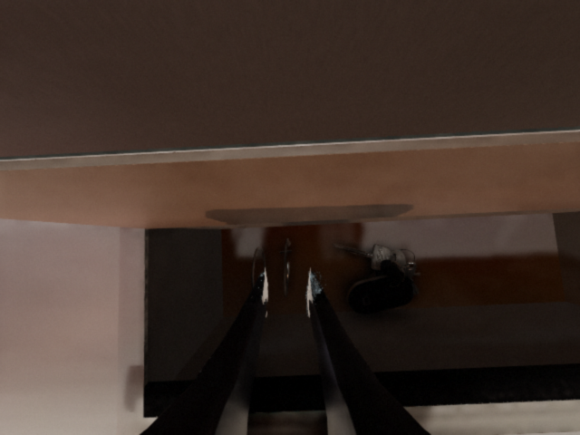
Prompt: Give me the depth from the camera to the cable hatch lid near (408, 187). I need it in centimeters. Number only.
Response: 3.8

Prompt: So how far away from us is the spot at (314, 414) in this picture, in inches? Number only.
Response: 3.7

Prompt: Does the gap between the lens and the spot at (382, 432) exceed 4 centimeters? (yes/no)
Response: yes

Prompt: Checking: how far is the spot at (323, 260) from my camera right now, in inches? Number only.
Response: 8.2

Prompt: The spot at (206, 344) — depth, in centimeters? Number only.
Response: 15.4

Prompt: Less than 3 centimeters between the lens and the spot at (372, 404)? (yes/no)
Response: no

